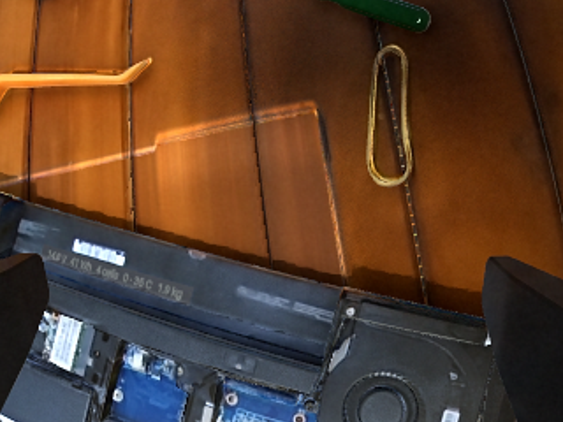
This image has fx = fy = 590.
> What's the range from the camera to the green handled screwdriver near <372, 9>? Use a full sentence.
The camera sees the green handled screwdriver near <372, 9> at a depth of 12.7 in.
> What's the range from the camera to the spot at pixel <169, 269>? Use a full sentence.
The camera sees the spot at pixel <169, 269> at a depth of 12.5 in.
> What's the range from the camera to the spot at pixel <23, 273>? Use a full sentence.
The camera sees the spot at pixel <23, 273> at a depth of 4.0 in.
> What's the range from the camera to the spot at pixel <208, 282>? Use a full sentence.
The camera sees the spot at pixel <208, 282> at a depth of 12.3 in.
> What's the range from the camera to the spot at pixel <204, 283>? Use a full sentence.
The camera sees the spot at pixel <204, 283> at a depth of 12.3 in.
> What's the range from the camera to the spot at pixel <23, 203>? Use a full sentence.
The camera sees the spot at pixel <23, 203> at a depth of 13.8 in.
